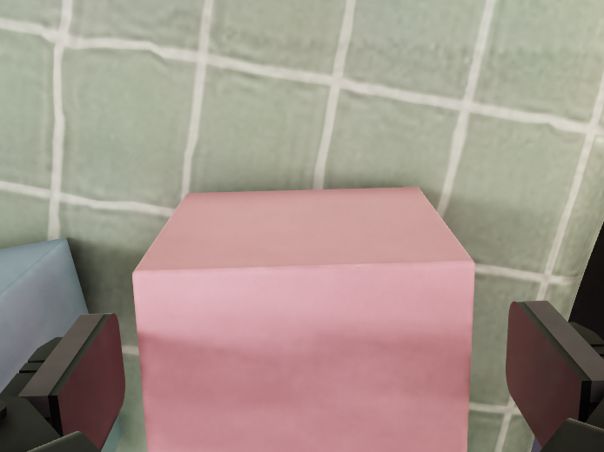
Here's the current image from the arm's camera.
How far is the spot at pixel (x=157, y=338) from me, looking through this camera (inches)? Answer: 5.3 inches
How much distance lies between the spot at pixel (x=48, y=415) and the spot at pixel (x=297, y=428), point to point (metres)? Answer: 0.053 metres
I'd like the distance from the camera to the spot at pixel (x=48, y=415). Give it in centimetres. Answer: 10.9 centimetres
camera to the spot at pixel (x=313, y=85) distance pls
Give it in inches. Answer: 7.5 inches
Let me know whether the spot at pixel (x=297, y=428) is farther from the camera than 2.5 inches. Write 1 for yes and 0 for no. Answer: 1
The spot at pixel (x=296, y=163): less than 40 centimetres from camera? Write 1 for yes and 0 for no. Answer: 1
